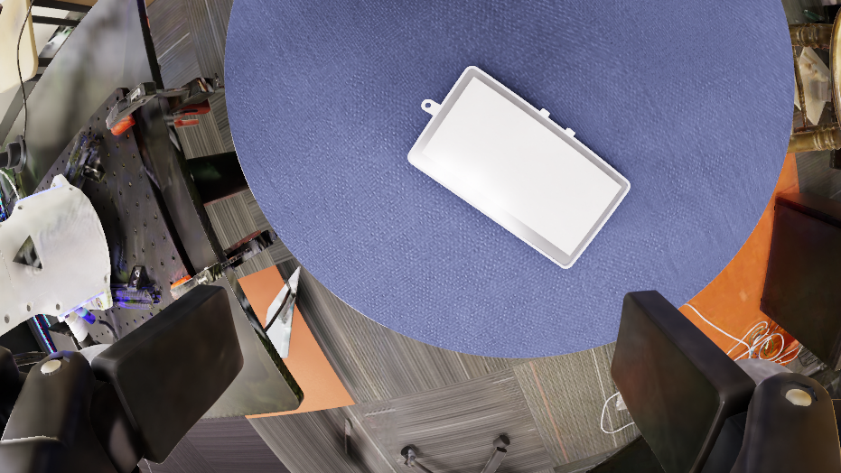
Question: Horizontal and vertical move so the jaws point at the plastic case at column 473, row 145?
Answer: 2.1 centimeters to the right and 3.1 centimeters up

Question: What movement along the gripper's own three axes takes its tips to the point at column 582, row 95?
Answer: 11.6 centimeters to the right, 7.7 centimeters up and 24.4 centimeters forward

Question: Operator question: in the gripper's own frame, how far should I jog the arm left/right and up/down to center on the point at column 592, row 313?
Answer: 14.2 centimeters to the right and 13.1 centimeters down

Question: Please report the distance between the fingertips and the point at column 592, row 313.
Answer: approximately 31.5 centimeters

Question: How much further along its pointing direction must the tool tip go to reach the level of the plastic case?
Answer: approximately 22.7 centimeters

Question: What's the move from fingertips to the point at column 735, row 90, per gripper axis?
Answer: 28.3 centimeters to the right, 9.7 centimeters up and 23.4 centimeters forward

